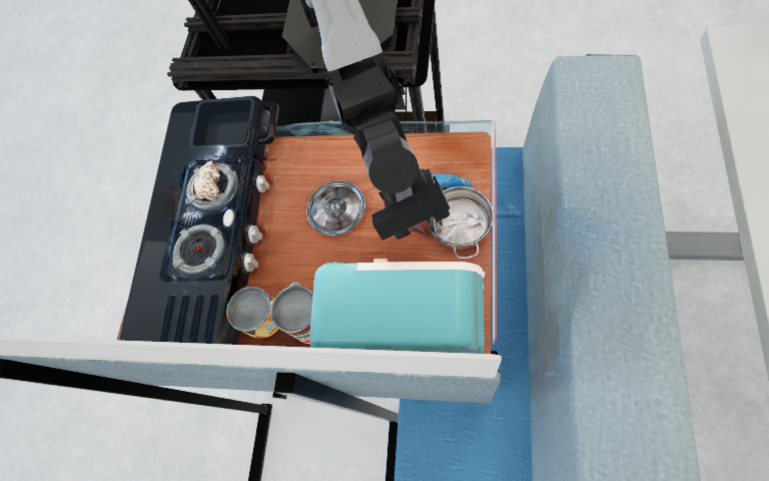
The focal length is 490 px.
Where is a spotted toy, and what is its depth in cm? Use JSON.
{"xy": [208, 190], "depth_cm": 77.8}
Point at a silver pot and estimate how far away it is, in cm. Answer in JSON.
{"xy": [468, 219], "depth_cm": 76.2}
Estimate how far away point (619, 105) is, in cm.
67.3
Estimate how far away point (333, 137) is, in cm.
86.4
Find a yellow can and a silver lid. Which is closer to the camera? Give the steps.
Yellow can: at (251, 312), depth ≈ 71.2 cm
Silver lid: at (336, 206), depth ≈ 79.8 cm
Depths: 71.2 < 79.8
Closer: yellow can
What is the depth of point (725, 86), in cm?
74.5
